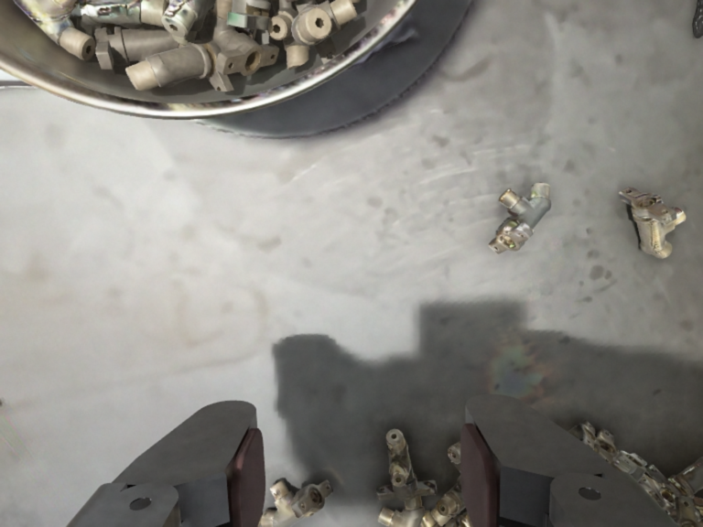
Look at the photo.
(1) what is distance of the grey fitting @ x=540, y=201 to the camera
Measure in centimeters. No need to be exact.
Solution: 28
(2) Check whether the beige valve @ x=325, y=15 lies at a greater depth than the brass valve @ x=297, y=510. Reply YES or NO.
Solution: NO
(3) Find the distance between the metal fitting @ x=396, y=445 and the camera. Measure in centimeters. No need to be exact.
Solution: 29
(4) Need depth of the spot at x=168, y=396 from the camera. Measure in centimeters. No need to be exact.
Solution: 29
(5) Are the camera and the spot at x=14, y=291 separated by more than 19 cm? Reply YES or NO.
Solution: YES
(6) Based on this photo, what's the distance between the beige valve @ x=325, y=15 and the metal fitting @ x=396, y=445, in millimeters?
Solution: 227
